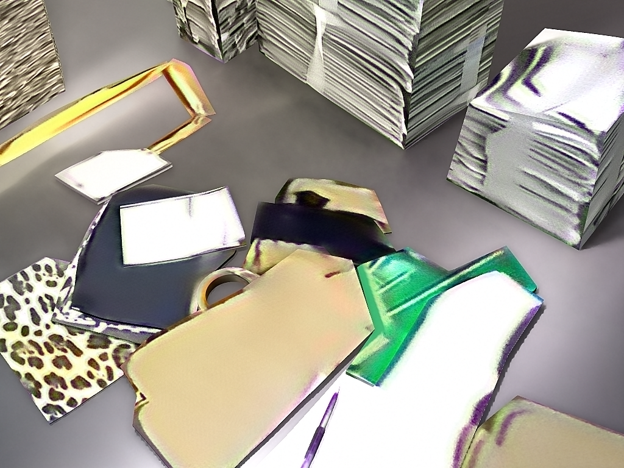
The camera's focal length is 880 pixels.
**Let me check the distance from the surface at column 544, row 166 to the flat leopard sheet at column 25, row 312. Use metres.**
0.592 m

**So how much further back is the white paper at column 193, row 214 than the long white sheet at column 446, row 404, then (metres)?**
0.171 m

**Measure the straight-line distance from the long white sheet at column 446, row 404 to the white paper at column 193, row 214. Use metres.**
0.376 m

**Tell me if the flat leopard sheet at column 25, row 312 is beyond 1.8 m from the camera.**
no

